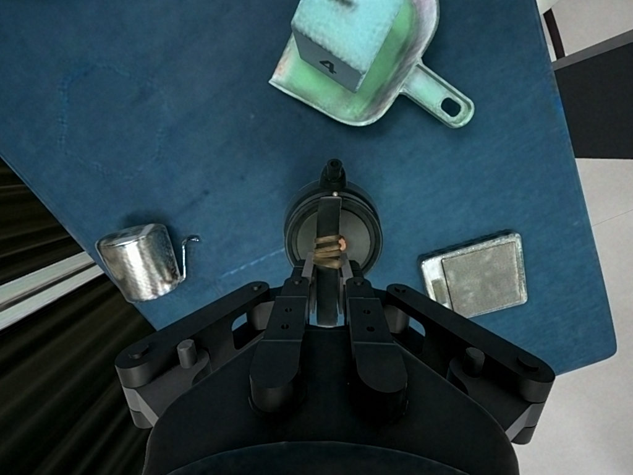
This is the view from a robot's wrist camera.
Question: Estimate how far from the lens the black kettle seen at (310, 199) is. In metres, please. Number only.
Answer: 0.189

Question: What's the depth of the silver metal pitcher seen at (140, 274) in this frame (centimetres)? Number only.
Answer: 27.8

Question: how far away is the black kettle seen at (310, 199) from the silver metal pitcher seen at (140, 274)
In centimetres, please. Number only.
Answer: 22.8

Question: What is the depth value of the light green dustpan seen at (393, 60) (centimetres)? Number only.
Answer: 25.3

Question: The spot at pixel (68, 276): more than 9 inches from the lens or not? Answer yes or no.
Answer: yes

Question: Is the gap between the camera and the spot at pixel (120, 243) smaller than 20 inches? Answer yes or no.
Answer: yes

